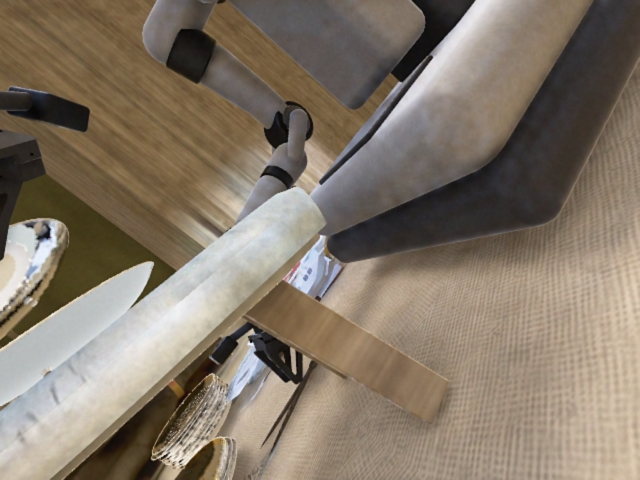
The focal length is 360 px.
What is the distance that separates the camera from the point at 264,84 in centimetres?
70.1

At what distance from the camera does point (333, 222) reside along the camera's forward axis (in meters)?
0.591

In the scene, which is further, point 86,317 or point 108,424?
point 86,317

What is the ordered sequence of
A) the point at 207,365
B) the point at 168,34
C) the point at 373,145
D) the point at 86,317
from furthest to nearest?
1. the point at 207,365
2. the point at 168,34
3. the point at 373,145
4. the point at 86,317

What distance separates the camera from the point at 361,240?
0.564 meters

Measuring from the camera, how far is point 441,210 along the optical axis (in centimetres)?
36.7

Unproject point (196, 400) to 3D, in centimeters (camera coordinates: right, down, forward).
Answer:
(-32.2, 41.8, 93.8)

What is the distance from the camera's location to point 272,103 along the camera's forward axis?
70.3cm

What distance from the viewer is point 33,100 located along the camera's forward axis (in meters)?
0.284

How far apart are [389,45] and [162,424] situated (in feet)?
3.838

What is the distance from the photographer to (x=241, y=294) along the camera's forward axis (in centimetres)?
24.8

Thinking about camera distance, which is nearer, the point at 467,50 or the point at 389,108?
the point at 467,50

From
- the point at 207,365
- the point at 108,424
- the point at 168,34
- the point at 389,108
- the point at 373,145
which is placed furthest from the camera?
the point at 207,365

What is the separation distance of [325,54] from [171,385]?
107.3 cm

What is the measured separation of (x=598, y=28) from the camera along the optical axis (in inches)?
13.32

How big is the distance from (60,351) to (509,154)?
0.387 meters

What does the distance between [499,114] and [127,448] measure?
46.99 inches

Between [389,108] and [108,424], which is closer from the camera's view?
[108,424]

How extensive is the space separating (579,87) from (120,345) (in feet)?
1.336

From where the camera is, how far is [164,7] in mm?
601

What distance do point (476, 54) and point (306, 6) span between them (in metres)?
0.278

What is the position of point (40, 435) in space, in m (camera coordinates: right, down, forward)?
(-0.149, 0.104, 0.192)

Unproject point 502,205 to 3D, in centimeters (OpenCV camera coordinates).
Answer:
(15.2, -2.9, 30.0)
